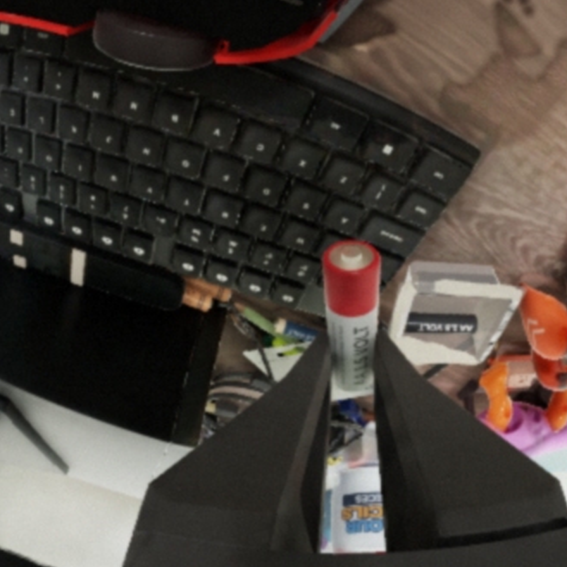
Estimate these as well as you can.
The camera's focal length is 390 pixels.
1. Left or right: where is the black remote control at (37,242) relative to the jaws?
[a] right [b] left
[b]
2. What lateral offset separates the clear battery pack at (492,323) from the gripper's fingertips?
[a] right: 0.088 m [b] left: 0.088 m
[a]
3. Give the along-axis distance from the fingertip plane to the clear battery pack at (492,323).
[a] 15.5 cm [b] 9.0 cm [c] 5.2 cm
[b]
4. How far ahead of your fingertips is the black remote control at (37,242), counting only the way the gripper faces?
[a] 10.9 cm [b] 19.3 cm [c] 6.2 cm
[c]
